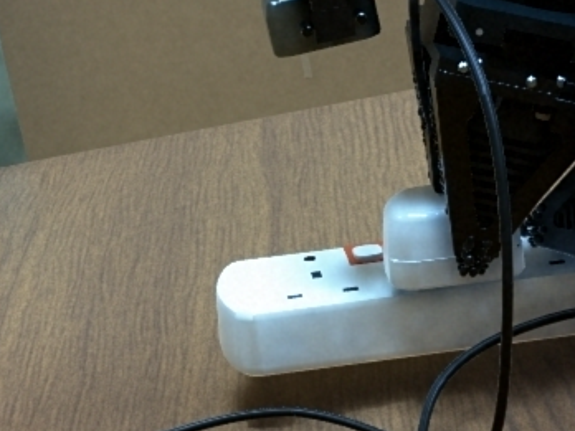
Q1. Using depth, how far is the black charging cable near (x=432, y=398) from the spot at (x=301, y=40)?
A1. Approx. 144 mm.

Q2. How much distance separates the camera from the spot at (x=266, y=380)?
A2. Approx. 1112 mm.

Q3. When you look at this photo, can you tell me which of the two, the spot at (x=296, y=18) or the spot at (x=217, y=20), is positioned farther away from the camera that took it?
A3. The spot at (x=217, y=20).

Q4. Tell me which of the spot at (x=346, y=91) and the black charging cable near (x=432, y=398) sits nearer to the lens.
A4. The black charging cable near (x=432, y=398).

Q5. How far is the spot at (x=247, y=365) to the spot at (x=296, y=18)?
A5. Approx. 138 mm.

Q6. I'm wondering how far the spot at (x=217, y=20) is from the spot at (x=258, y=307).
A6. Approx. 492 mm.

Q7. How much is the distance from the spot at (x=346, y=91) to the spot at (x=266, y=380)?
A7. Approx. 440 mm.

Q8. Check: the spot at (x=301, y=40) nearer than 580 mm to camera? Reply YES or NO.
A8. NO.

